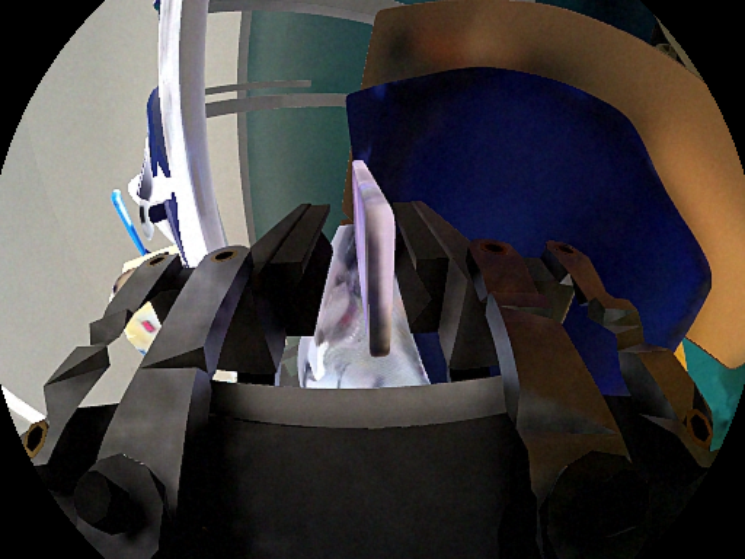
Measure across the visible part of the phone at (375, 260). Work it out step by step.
Real size ≈ 9.6 cm
Edges: (372, 174), (379, 358)
Apparent size = √((379 − 372)² + (358 − 174)²) = 184 px
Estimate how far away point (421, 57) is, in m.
0.163
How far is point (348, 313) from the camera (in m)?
0.322
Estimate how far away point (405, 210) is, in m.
0.093
